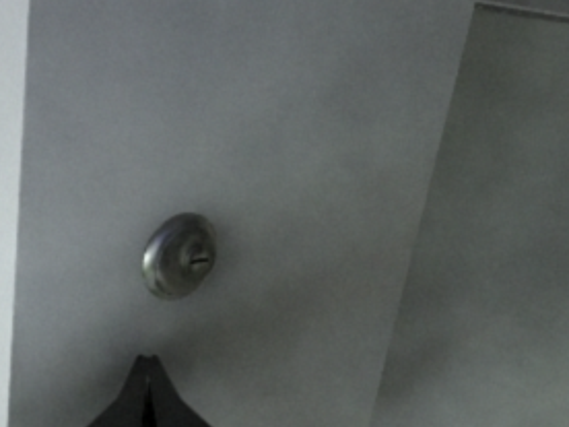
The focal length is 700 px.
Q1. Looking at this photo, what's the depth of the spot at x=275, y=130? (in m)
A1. 0.198 meters

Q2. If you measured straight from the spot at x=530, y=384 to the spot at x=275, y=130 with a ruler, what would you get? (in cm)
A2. 37.3 centimeters

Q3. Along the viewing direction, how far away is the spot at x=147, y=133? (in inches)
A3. 6.5 inches

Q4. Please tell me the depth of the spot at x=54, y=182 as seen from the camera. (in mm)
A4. 151 millimeters

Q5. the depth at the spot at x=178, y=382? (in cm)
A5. 20.1 centimeters

